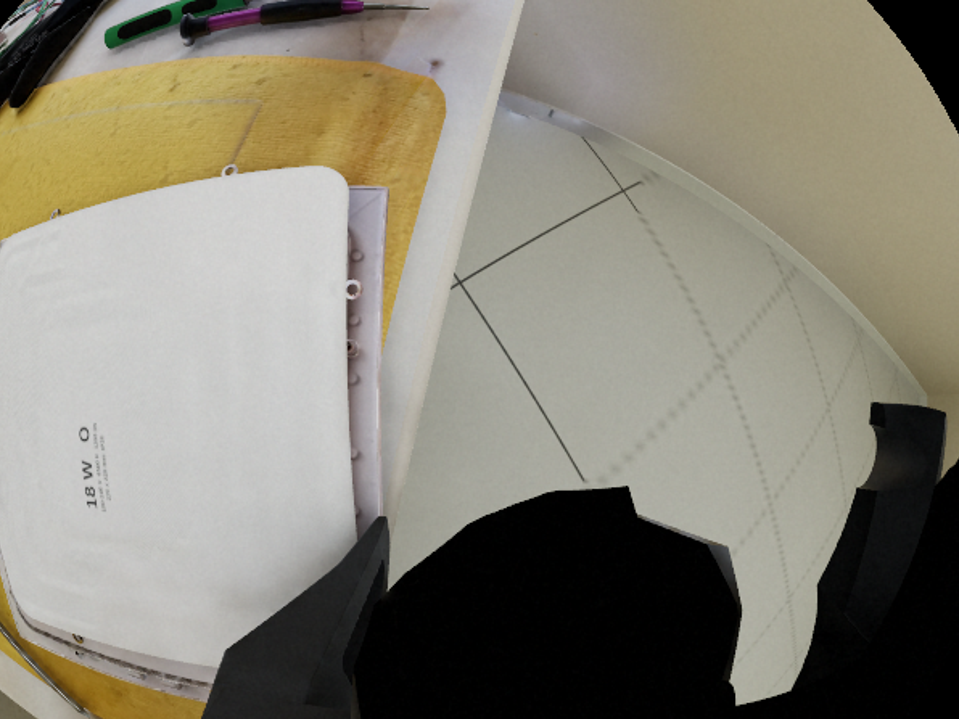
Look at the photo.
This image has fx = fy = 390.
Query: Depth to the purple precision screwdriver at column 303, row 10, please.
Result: It's roughly 12.5cm from the lens.
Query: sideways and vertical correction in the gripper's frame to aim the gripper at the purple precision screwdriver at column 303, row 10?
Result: The alignment correction needed for the purple precision screwdriver at column 303, row 10 in the end effector's frame is 7.7cm to the left and 21.5cm up.
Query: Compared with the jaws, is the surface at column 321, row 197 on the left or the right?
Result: Left, no doubt.
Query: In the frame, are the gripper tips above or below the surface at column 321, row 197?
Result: In the frame, the gripper tips are below the surface at column 321, row 197.
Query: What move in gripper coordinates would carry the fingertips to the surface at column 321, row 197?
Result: Using the gripper's own axes, the move from the fingertips to the surface at column 321, row 197 is 4.9cm to the left, 10.5cm up and 4.8cm forward.
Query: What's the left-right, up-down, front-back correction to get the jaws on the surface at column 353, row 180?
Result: You'd move 4.1cm to the left, 11.1cm up and 6.4cm forward.
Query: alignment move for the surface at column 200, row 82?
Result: 12.5cm to the left and 17.7cm up, roughly.
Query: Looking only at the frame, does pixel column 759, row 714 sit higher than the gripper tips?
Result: No.
